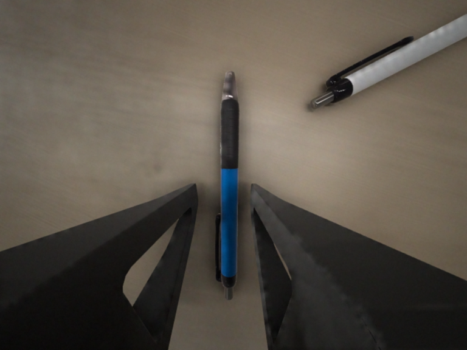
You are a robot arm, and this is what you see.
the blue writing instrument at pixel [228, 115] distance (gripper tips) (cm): 4
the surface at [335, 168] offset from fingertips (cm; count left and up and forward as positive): (-7, +1, +1)
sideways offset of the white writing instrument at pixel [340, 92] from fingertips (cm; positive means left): -6
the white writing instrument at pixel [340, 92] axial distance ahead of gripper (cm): 2
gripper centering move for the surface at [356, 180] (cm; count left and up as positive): (-9, +0)
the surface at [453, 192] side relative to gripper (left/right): right
